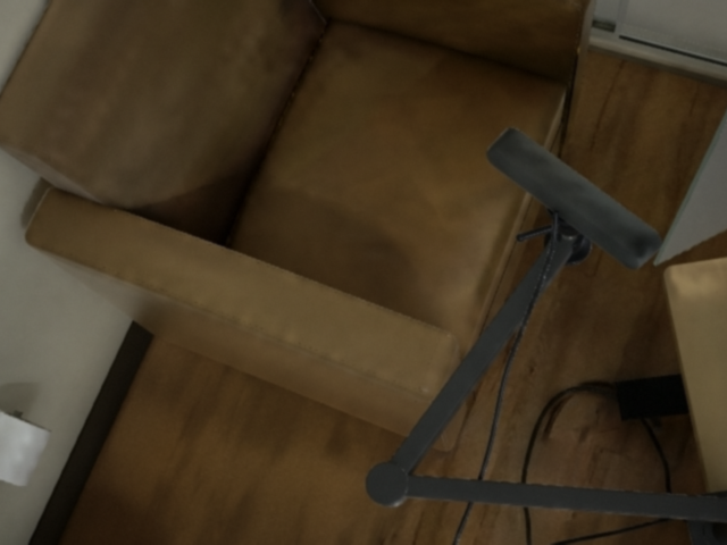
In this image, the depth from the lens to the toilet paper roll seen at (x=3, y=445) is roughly 1.6 m.
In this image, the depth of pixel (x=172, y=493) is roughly 2.1 m.
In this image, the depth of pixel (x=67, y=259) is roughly 1.5 m.
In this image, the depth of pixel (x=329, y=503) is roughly 2.0 m.
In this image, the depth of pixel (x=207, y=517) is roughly 2.0 m.
